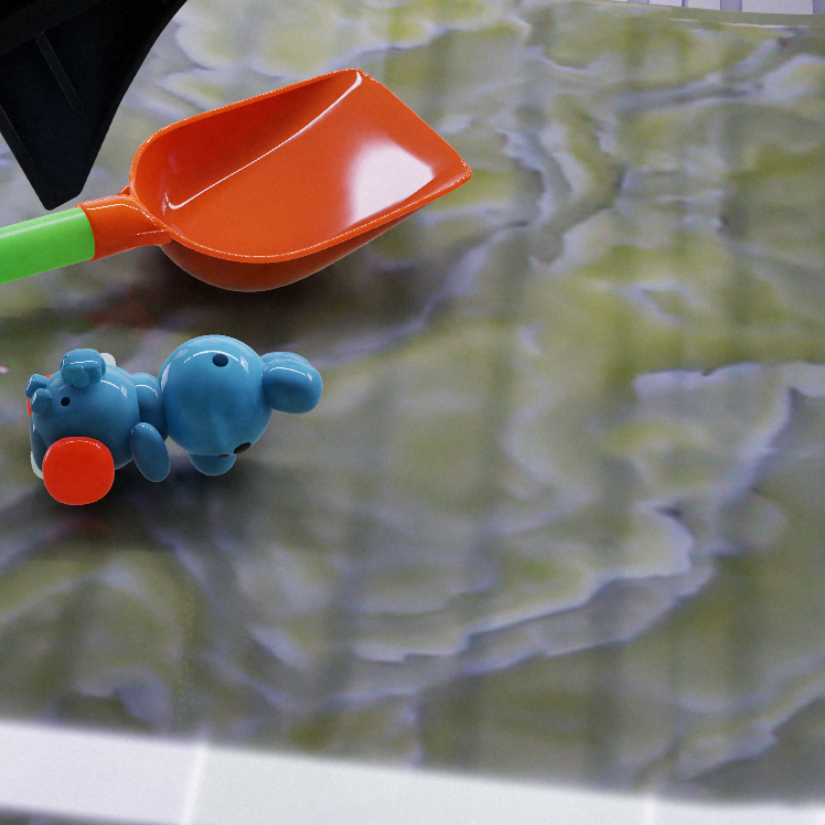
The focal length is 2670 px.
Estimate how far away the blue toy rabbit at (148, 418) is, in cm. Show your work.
Actual span ≈ 9.2 cm
Opposite edges: (29, 431), (318, 402)
Apparent span = √((318 - 29)² + (431 - 402)²) = 290 px
Distance = focal length · actual span / apparent span = 2670 · 9.2 / 290 = 84.7 cm
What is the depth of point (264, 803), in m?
0.745
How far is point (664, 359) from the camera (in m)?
0.929
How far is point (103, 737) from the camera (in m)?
0.765
